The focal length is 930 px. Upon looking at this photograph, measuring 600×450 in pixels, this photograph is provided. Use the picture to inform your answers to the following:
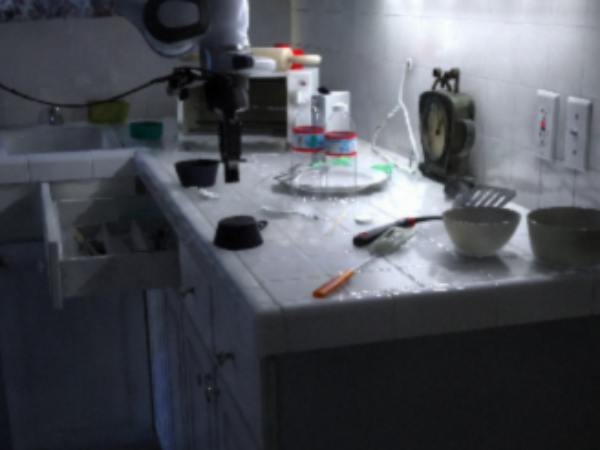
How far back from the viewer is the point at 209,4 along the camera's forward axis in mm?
1577

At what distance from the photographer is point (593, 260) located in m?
1.37

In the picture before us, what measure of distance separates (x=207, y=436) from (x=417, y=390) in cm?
56.7

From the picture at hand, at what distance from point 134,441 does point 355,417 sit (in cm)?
151.0

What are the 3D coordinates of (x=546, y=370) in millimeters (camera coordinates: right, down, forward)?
(369, 218, 1386)

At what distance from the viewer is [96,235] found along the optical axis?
2293mm

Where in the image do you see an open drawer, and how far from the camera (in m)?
(154, 273), 1.931 m

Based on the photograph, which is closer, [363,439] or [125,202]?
[363,439]

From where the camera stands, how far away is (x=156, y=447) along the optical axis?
279.6 centimetres

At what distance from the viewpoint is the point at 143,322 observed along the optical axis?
8.520 ft

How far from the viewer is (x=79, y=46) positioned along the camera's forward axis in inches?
117.54

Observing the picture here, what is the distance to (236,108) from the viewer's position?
1.60 meters

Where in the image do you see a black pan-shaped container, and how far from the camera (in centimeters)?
(209, 171), 198.6 centimeters

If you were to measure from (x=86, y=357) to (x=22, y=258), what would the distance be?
13.07 inches

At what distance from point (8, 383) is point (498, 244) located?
160.2cm

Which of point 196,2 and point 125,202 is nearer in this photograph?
point 196,2

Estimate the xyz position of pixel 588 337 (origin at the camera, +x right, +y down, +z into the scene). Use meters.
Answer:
(0.433, 0.169, 1.393)

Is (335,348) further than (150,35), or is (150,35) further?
(150,35)

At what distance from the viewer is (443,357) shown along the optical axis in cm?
133.2
